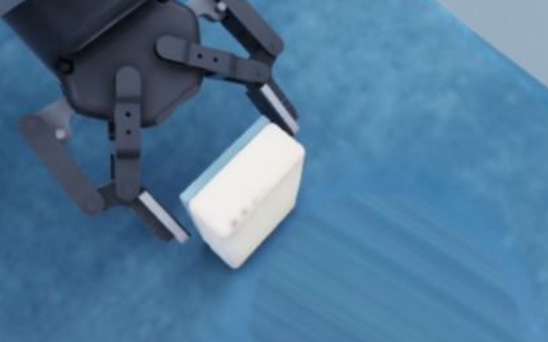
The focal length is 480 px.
Q1. Less than 710mm from the camera: is that where the spot at column 139, row 291 is? Yes or no?
A1. Yes.

Q2. Tell me the distance from the viewpoint to the sponge at column 230, row 222. Measure in mm. Leave out the unit.
A2. 249

Q3. What is the direct line distance between the spot at column 528, row 226 and the spot at column 340, row 200 in mm? Leave out the unit.
A3. 150

Q4. 910mm: is the spot at column 528, row 226 farther than that from the camera? Yes or no?
A4. No.

Q5. Work out which of the spot at column 132, row 42 and the spot at column 495, row 79 is closer to the camera.
A5. spot at column 132, row 42

Q6. Estimate the true distance between the spot at column 163, row 114 and the spot at column 139, row 291. Measure in mm. Leave out the unit.
A6. 143

Q7. The spot at column 153, row 188: less than 200mm from camera? Yes or no?
A7. No.

Q8. Hey, which is nearer the camera, the spot at column 163, row 114 or the spot at column 340, row 200?
A8. spot at column 163, row 114

